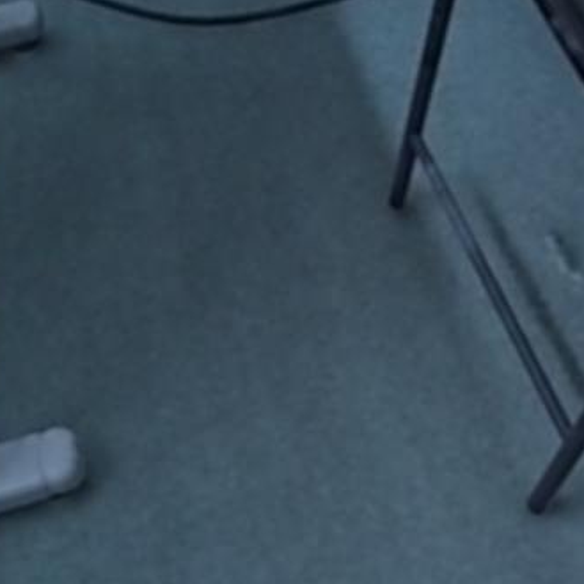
camera-to-pixel (400, 52) distance (cm): 126.2
pixel (489, 94) → pixel (448, 242) length (cm): 24.0
pixel (82, 7) minus pixel (228, 245) depth (cm): 34.7
sensor-to-pixel (517, 361) distance (cm): 93.1
pixel (448, 242) vs pixel (38, 158) nearer: pixel (448, 242)
pixel (489, 94) depth estimate (cm): 117.9
